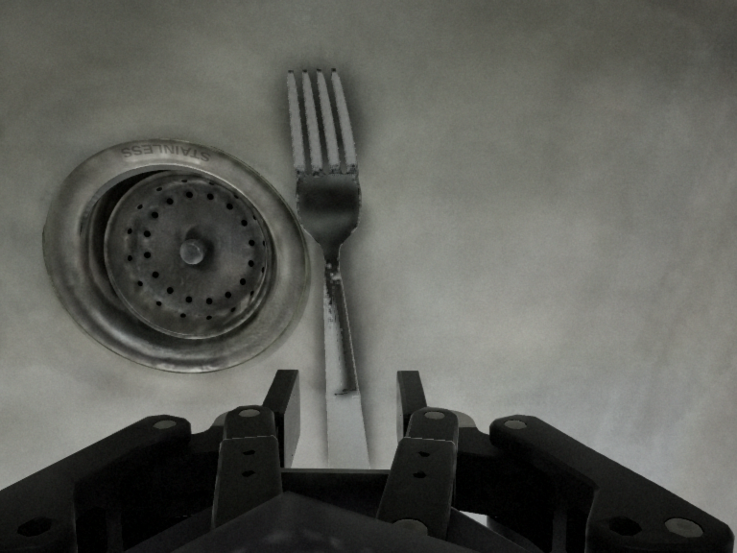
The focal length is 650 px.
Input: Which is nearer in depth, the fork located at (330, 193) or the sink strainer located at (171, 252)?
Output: The fork.
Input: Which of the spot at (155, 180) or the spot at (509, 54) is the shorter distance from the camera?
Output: The spot at (509, 54).
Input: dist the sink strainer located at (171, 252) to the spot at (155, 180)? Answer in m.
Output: 0.040 meters.
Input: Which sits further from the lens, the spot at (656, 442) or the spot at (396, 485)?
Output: The spot at (656, 442).
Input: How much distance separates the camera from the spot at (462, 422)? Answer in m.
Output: 0.168 meters.
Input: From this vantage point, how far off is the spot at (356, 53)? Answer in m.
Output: 0.239 meters.
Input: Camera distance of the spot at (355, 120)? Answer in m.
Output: 0.251 meters.
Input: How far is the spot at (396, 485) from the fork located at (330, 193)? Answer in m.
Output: 0.168 meters.
